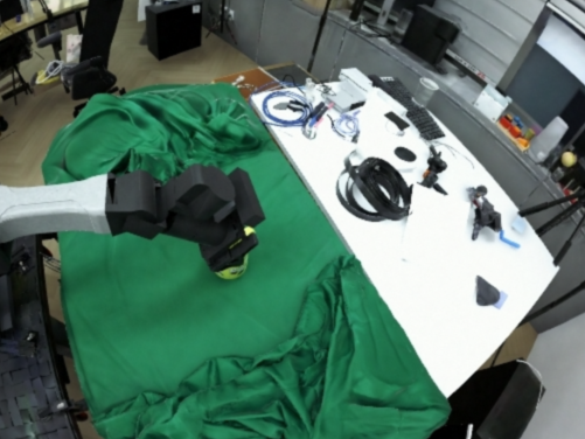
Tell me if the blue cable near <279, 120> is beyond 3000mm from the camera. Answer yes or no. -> no
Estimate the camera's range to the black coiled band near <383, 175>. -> 976mm
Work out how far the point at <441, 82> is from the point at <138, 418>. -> 1832mm
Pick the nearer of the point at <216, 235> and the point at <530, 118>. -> the point at <216, 235>
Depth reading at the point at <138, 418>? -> 460mm
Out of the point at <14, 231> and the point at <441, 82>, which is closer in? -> the point at <14, 231>
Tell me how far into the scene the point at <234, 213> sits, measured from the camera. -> 492mm
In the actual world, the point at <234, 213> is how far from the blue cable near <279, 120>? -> 653mm
